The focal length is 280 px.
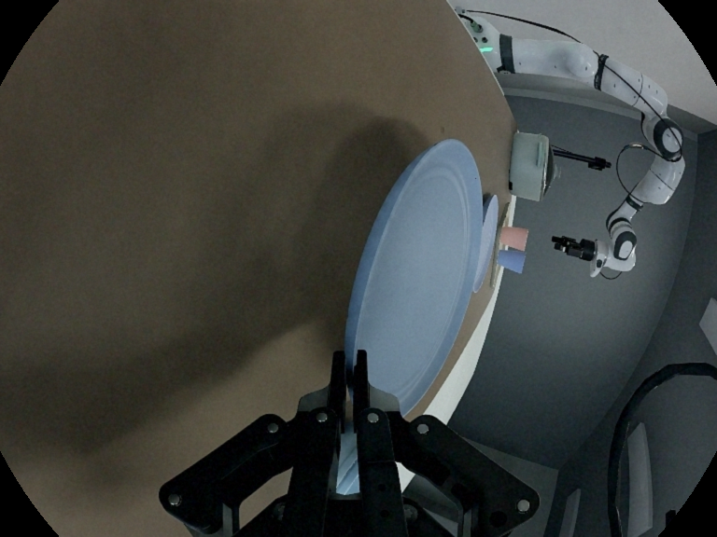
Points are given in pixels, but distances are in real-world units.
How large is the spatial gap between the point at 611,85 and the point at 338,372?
91.7 centimetres

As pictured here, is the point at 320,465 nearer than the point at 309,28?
Yes

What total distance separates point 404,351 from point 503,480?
14.6cm

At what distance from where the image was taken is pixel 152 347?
92mm

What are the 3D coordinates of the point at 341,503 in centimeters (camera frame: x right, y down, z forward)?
(-0.5, 7.3, 6.4)

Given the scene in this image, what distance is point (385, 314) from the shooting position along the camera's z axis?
16.4 centimetres

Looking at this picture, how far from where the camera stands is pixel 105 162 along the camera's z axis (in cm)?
6.2

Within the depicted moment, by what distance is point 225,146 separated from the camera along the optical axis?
0.100 meters

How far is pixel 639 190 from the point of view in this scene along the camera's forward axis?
53.3 centimetres

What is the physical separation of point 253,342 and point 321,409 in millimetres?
63

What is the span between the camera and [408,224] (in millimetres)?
161

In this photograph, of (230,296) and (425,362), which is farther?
(425,362)

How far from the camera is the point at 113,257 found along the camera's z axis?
7.3cm

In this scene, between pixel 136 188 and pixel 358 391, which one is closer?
pixel 136 188

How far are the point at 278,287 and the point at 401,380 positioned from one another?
0.140 m

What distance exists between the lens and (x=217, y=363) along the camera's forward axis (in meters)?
0.122

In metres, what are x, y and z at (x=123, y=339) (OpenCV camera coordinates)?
(-0.093, 0.028, 0.080)
